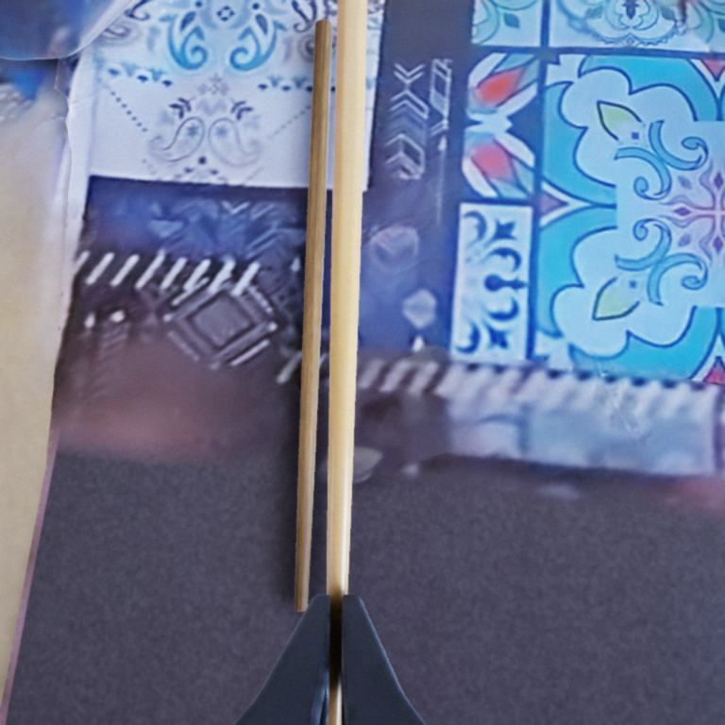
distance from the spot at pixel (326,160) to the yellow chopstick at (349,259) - 0.111 m
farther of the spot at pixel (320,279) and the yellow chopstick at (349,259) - the spot at pixel (320,279)
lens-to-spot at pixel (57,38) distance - 0.201 m
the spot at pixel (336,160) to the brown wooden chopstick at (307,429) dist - 0.102 m
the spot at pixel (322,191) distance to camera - 0.202 m
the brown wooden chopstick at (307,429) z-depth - 0.188 m
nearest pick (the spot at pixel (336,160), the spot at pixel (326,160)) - the spot at pixel (336,160)
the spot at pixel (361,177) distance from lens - 0.117 m
